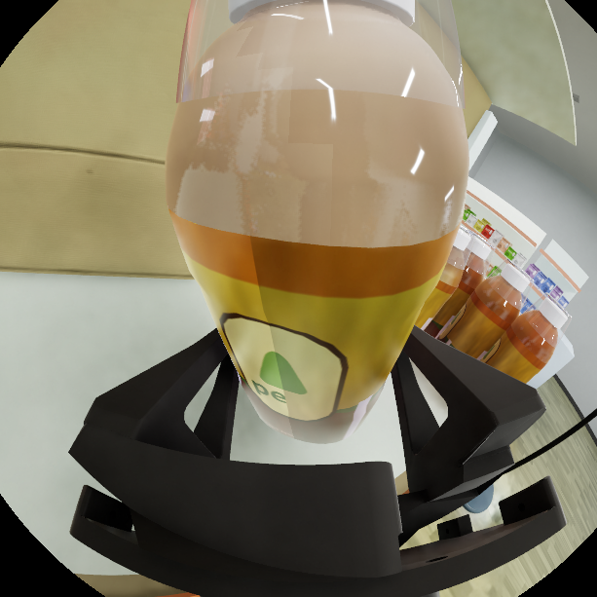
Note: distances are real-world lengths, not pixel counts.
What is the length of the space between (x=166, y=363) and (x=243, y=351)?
27 millimetres

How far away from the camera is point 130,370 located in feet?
0.599

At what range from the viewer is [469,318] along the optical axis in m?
0.260

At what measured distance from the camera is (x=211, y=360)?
8.4 centimetres

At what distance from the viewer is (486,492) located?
1043mm

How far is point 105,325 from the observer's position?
0.201 meters

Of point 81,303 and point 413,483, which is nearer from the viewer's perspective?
point 413,483

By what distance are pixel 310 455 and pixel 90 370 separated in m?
0.194

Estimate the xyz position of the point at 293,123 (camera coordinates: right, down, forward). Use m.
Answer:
(-0.001, -0.020, 0.025)

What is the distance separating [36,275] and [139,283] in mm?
140

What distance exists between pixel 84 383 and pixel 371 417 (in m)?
0.264

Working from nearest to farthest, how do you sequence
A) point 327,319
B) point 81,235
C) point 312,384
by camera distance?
point 327,319, point 312,384, point 81,235

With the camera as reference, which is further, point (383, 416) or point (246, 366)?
point (383, 416)

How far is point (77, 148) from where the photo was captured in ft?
0.399

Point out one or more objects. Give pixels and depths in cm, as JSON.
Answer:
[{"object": "drink bottle", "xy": [354, 215], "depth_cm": 3.0}]

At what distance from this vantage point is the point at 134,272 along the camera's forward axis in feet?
0.843

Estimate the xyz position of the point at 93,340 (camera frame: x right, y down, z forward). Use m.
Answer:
(-0.185, 0.041, 0.184)

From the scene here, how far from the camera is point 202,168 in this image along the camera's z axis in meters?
0.032
